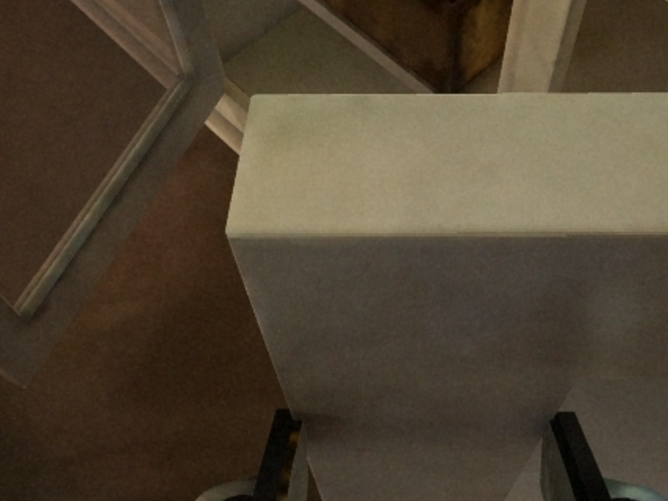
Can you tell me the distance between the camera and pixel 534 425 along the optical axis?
0.634 feet

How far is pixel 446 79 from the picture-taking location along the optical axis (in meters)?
0.788

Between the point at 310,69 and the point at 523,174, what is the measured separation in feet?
3.772

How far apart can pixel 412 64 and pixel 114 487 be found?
25.43 inches

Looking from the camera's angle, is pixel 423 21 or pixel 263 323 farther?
pixel 423 21

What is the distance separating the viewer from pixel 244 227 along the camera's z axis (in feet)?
0.377

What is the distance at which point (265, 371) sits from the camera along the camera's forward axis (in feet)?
3.733

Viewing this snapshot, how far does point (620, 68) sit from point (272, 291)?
2.526 feet

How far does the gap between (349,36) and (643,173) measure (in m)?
0.786

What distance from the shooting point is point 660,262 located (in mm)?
118

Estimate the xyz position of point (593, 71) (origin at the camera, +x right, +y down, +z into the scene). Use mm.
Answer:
(257, -177, 817)

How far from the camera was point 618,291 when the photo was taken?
5.01 inches

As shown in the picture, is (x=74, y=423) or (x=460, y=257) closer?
(x=460, y=257)

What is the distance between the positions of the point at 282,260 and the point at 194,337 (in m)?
1.068

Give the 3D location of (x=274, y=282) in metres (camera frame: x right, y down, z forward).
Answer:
(-0.009, 0.005, 0.127)

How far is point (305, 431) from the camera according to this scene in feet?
0.657

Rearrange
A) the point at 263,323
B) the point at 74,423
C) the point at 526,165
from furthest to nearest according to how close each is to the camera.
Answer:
1. the point at 74,423
2. the point at 263,323
3. the point at 526,165

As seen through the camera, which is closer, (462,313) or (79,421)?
(462,313)

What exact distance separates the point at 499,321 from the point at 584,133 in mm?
36

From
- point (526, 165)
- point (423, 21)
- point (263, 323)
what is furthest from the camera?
point (423, 21)

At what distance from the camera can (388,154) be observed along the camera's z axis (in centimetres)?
11.9

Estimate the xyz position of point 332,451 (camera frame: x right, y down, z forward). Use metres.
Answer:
(0.000, 0.051, 0.218)

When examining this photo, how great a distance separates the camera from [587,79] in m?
0.813
